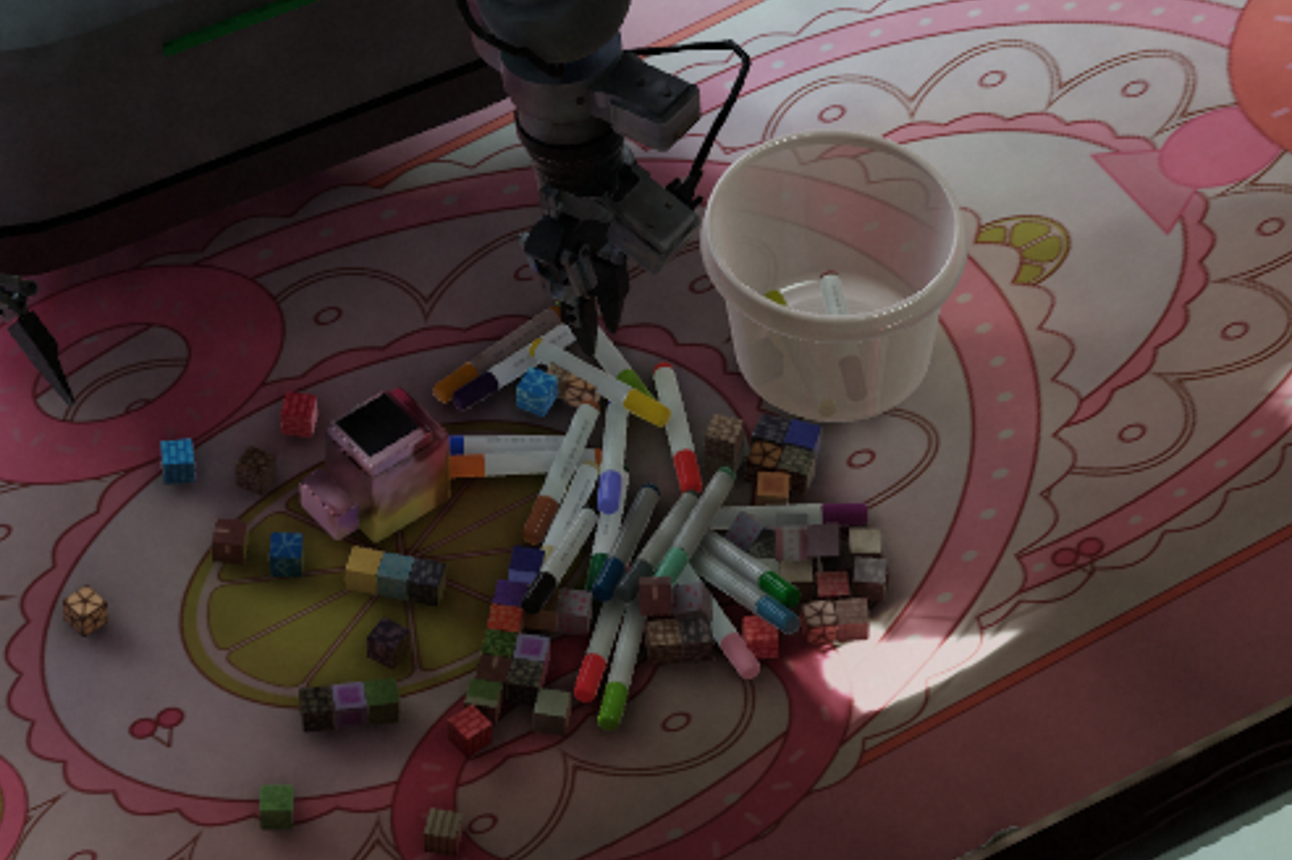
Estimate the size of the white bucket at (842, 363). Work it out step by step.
Actual size ≈ 18.5 cm
Edge pixels: (796, 132), (891, 408)
Apparent size = √((891 − 796)² + (408 − 132)²) = 292 px
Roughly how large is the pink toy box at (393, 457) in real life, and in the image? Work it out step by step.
Actual size ≈ 10.3 cm
Edge pixels: (306, 510), (442, 429)
Apparent size = √((442 − 306)² + (510 − 429)²) = 158 px
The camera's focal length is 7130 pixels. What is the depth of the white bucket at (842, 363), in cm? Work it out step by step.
Distance from the camera = focal length × actual size ÷ apparent size = 7130 × 18.5 ÷ 292 = 451.7 cm
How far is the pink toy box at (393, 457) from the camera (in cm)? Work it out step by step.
Distance from the camera = focal length × actual size ÷ apparent size = 7130 × 10.3 ÷ 158 = 464.8 cm
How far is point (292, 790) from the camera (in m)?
4.320
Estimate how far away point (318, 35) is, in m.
4.523
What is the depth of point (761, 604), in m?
4.403
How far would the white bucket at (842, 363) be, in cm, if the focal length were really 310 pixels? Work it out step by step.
Distance from the camera = focal length × actual size ÷ apparent size = 310 × 18.5 ÷ 292 = 19.6 cm
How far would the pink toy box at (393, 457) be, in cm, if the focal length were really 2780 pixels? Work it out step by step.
Distance from the camera = focal length × actual size ÷ apparent size = 2780 × 10.3 ÷ 158 = 181.2 cm
